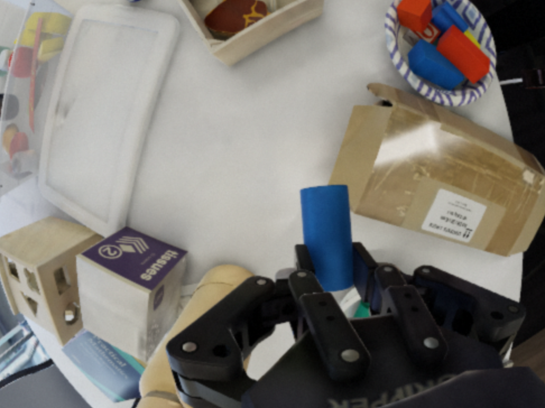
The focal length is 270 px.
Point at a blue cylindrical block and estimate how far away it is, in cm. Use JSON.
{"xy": [324, 241], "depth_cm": 14.9}
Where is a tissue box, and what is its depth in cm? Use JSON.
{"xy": [141, 279], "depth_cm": 26.9}
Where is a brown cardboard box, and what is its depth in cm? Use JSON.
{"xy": [458, 198], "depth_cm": 25.1}
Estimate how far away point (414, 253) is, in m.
0.325
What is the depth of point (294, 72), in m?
0.300
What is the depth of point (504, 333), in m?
0.063
